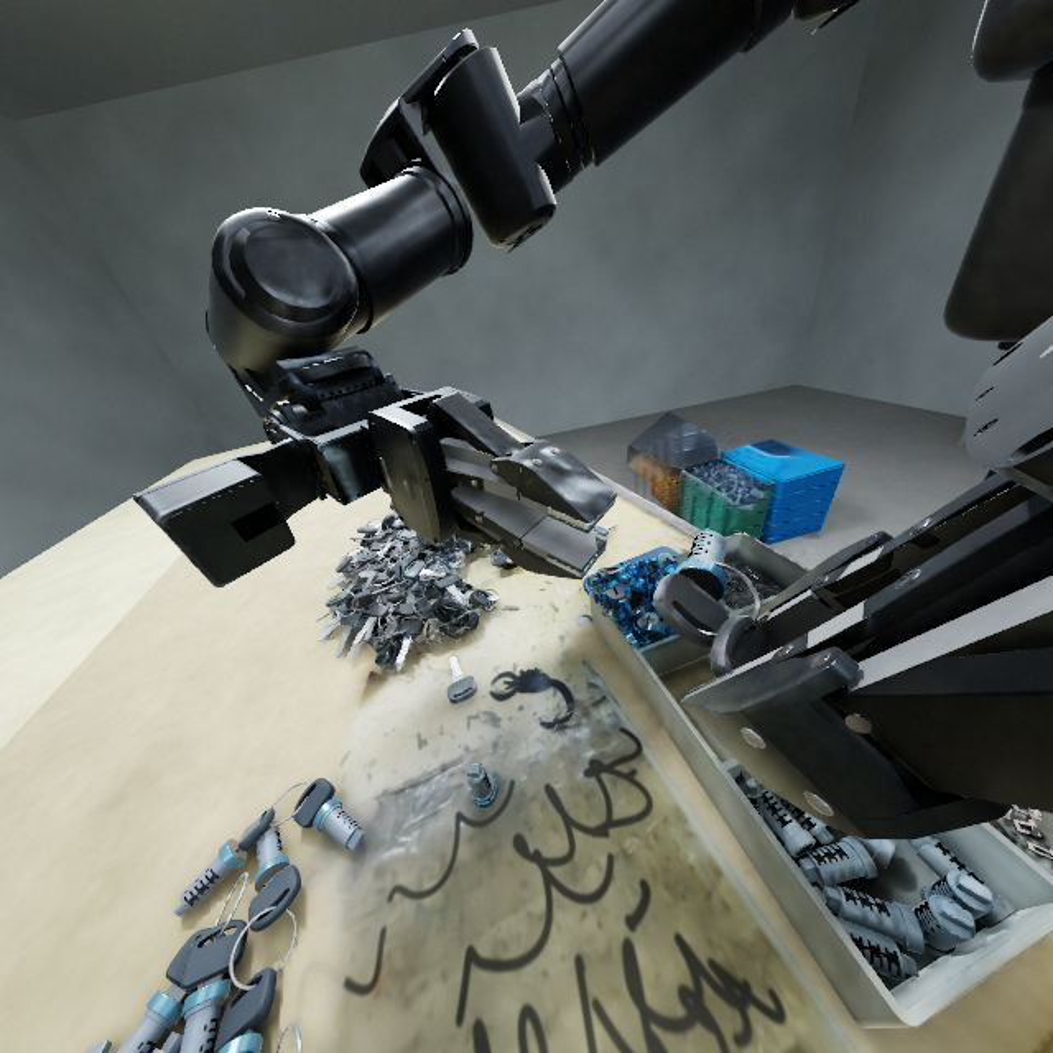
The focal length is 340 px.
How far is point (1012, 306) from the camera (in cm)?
21.9
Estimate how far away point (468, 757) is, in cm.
25.3
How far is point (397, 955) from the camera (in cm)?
17.7
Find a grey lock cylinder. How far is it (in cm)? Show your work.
Position in the image: (941, 923)
Endpoints: (923, 931), (970, 914)
Apparent size = sqrt((970 - 923)**2 + (931 - 914)**2) = 50 px
Physical size ~ 2.2 cm
Depth = focal length * physical size / apparent size = 340 * 2.2 / 50 = 15.0 cm
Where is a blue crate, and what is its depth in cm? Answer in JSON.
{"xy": [802, 477], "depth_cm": 144.5}
